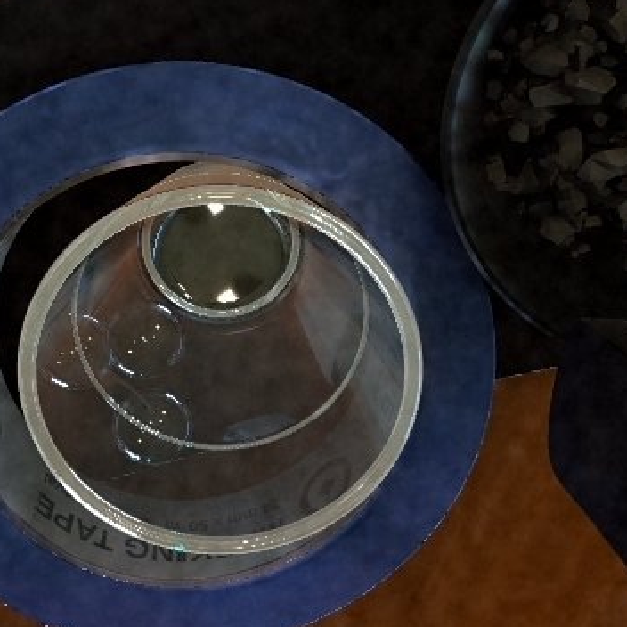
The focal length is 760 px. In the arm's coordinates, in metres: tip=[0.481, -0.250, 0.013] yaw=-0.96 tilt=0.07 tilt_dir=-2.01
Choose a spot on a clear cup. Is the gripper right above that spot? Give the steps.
Clear cup: pixel (259, 355)
Spot straight below the gripper: (218, 253)
Offset right in the picture ≈ 0.007 m
Offset up in the picture ≈ -0.014 m
Picture right, in the arm's axes = (cos(yaw), sin(yaw)) = (cos(-0.96), sin(-0.96)) = (0.574, -0.819)
Picture up, in the arm's axes = (-sin(yaw), cos(yaw)) = (0.819, 0.574)
Move = offset right × picture right + offset up × picture up = 0.007 × (0.574, -0.819) + (-0.014) × (0.819, 0.574) = (-0.007, -0.014) m
New position = tip + move = (0.481, -0.250) + (-0.007, -0.014) = (0.474, -0.264) m
Distance to move = √((-0.007)² + (-0.014)²) = 0.016 m
Lined up (within 0.02 m)? 0.016 < 0.02, so yes
